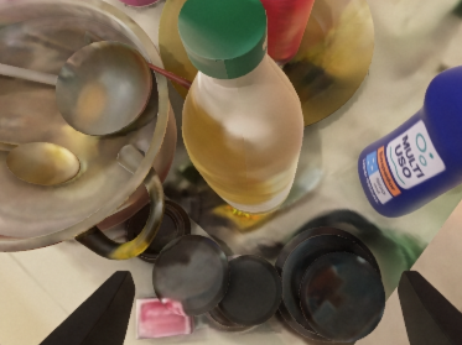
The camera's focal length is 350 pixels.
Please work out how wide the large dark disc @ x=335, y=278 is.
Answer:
Best guess: 0.078 m.
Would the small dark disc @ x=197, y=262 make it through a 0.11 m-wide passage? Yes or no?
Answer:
yes
